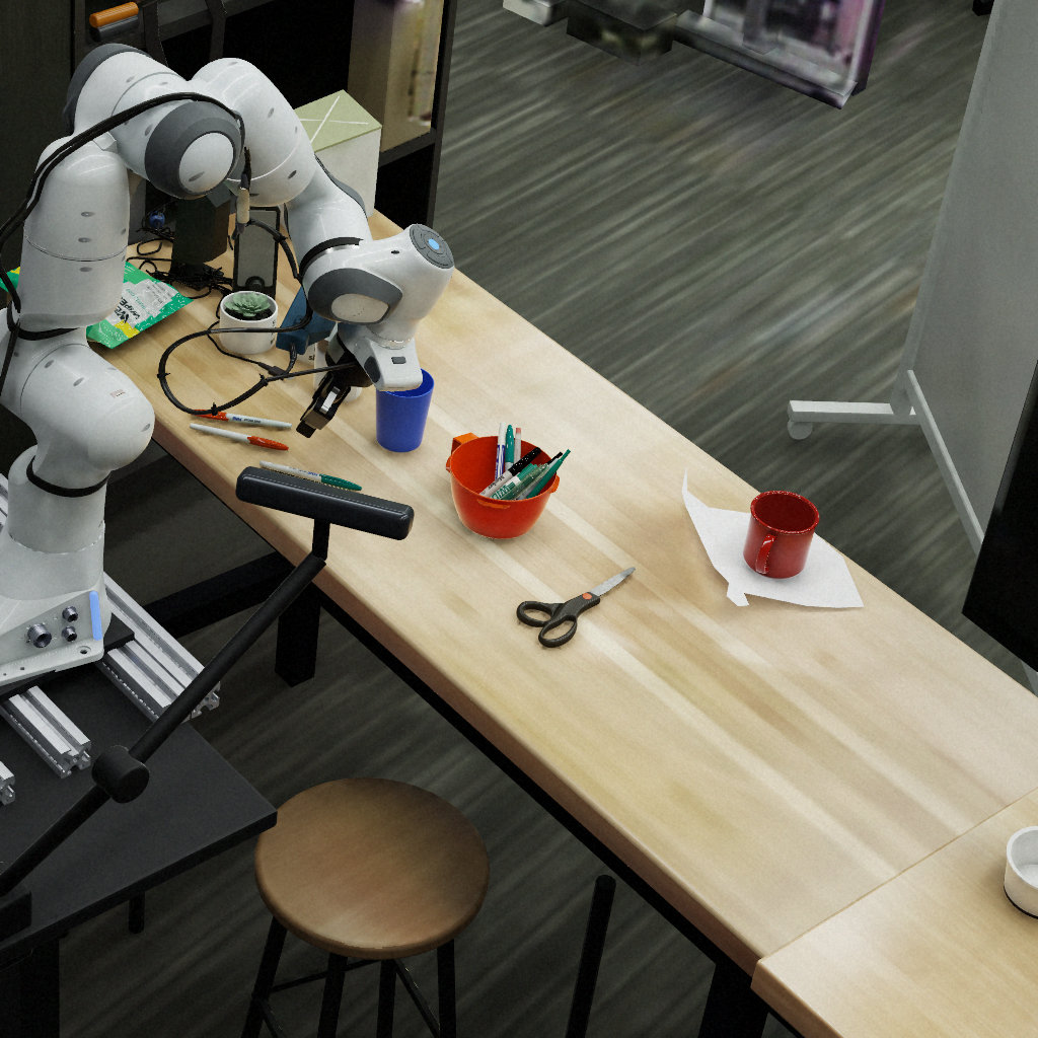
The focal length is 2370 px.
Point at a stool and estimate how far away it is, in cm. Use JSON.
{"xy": [432, 877], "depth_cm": 302.8}
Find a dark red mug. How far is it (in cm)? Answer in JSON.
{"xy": [771, 533], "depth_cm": 296.2}
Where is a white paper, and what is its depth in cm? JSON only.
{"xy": [814, 584], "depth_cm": 300.9}
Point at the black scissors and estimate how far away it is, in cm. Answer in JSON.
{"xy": [567, 611], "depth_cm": 289.3}
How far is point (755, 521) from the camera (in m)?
2.975
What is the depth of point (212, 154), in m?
2.463
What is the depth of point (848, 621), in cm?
296.2
